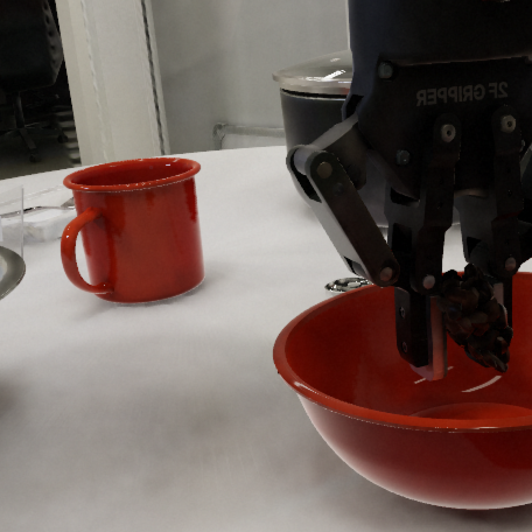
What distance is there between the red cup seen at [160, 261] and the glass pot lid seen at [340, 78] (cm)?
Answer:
I get 20.4 cm.
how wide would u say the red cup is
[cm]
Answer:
About 9.4 cm, judging by the image.
